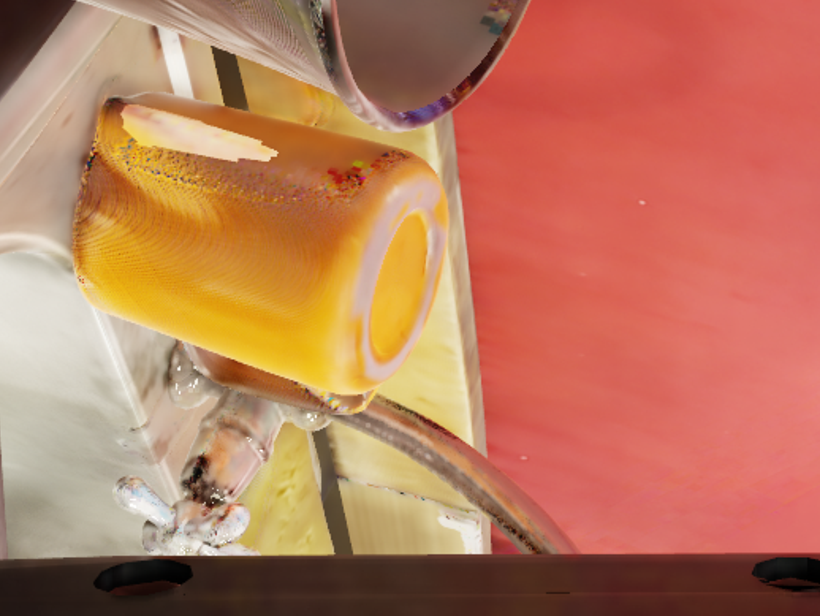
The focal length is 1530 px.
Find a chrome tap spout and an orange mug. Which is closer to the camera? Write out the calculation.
Chrome tap spout: pixel (442, 456), depth ≈ 56.8 cm
Orange mug: pixel (317, 266), depth ≈ 47.1 cm
Depths: 47.1 < 56.8
Answer: orange mug
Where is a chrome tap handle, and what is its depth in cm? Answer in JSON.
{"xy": [168, 526], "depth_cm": 55.5}
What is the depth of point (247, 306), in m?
0.482
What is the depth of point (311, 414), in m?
0.585
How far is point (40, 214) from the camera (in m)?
0.484
